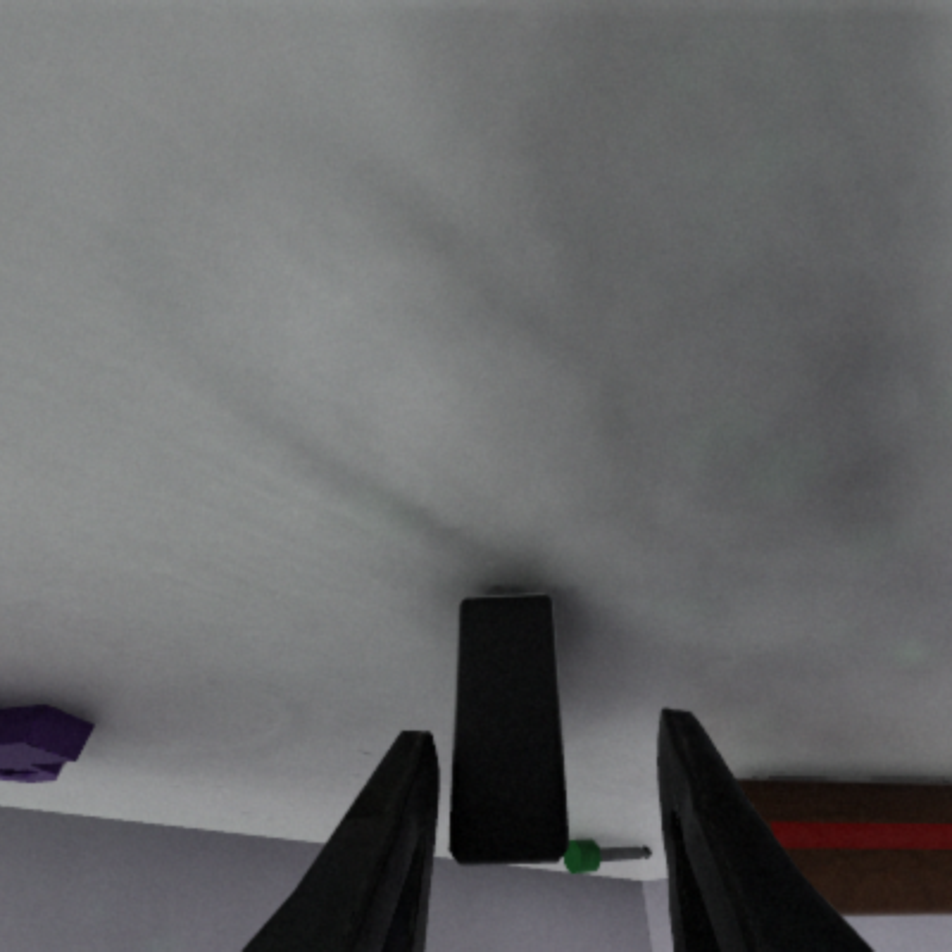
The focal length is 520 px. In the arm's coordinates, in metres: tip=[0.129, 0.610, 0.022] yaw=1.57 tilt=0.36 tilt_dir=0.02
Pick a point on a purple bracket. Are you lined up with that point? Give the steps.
Purple bracket: at (44, 746)
Where the gripper would land: (527, 673)
Error right in the image ≈ -0.132 m
Error up in the image ≈ -0.043 m
Image right, in the arm's axes = (cos(yaw), sin(yaw)) = (cos(1.57), sin(1.57)) = (0.001, 1.000)
Image up, in the arm's axes = (-sin(yaw), cos(yaw)) = (-1.000, 0.001)
Move = error right × image right + error up × image up = -0.132 × (0.001, 1.000) + (-0.043) × (-1.000, 0.001) = (0.043, -0.132) m
Goal = tip + move = (0.129, 0.610) + (0.043, -0.132) = (0.172, 0.478) m
Length of the move = √(0.043² + (-0.132)²) = 0.139 m
Lined up (within 0.02 m)? 0.139 ≥ 0.02, so no
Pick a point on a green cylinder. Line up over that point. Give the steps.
Green cylinder: at (589, 855)
Where the gripper would land: (527, 673)
Error right in the image ≈ 0.028 m
Error up in the image ≈ -0.273 m
Image right, in the arm's axes = (cos(yaw), sin(yaw)) = (cos(1.57), sin(1.57)) = (0.001, 1.000)
Image up, in the arm's axes = (-sin(yaw), cos(yaw)) = (-1.000, 0.001)
Move = error right × image right + error up × image up = 0.028 × (0.001, 1.000) + (-0.273) × (-1.000, 0.001) = (0.273, 0.028) m
Goal = tip + move = (0.129, 0.610) + (0.273, 0.028) = (0.402, 0.638) m
Length of the move = √(0.273² + 0.028²) = 0.274 m
Lined up to begin with (within 0.02 m)? 0.274 ≥ 0.02, so no
